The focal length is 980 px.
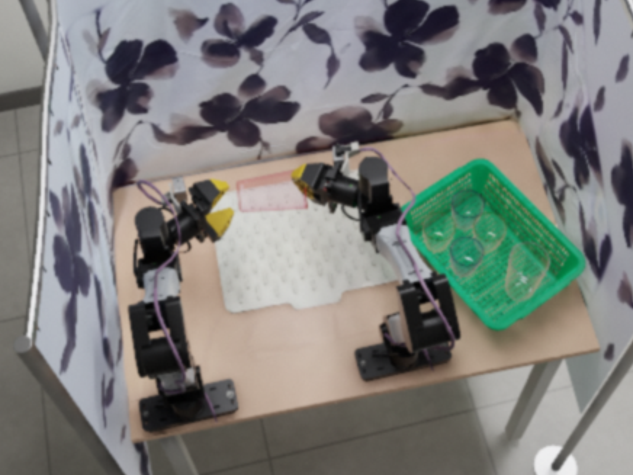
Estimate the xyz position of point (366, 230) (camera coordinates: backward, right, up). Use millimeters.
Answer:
(-1894, 96, 14)

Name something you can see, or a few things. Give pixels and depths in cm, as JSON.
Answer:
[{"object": "clear cup", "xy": [532, 272], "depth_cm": 216.4}, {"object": "transparent pink cup", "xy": [276, 193], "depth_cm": 198.9}]

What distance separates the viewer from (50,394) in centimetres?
146.3

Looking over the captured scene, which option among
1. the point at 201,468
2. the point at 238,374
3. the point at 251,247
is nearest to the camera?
the point at 238,374

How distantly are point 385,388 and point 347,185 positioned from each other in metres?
0.453

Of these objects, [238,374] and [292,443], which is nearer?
[238,374]

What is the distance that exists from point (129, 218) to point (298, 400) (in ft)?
1.949

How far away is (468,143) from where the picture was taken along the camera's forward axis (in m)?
2.381

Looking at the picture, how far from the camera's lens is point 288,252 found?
7.371ft

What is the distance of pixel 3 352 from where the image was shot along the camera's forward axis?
2.945 meters

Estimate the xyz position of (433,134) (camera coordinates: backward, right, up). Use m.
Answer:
(-2.395, 0.286, 0.252)

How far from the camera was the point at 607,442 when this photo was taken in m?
2.777

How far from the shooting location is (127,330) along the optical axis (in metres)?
2.165

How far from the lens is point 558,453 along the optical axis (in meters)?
2.649

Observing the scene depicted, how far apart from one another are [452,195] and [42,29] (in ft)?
3.151

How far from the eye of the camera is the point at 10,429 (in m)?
2.833

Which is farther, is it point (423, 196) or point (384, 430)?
point (384, 430)

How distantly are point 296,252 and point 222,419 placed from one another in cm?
41.5
